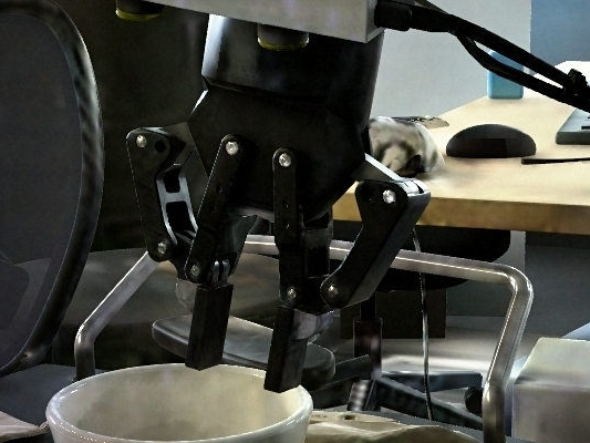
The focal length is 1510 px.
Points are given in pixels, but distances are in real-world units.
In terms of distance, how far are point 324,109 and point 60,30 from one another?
3.464ft

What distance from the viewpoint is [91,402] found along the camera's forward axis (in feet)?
2.568

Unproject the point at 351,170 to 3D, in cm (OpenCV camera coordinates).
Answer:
(2.3, -2.1, 62.7)

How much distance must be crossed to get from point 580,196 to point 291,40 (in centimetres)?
103.3

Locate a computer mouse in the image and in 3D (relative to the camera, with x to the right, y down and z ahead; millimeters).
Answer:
[487,143], at (229, -93, 1793)

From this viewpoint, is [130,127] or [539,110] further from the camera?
[130,127]

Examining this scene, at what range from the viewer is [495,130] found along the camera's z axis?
1.804 metres

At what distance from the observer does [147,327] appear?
1.981 meters

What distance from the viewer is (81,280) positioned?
2185 mm

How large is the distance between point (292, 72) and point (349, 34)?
83 millimetres

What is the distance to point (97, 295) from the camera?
6.908 ft

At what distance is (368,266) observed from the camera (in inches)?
24.41

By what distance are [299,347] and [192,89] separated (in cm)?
184.0

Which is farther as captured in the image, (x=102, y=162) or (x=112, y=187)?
(x=112, y=187)

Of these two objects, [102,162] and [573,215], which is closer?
[573,215]

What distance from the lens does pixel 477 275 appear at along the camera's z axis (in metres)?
0.941

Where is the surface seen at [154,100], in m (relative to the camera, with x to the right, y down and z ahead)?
(-0.230, -0.198, 2.472)

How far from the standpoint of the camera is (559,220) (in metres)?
1.505
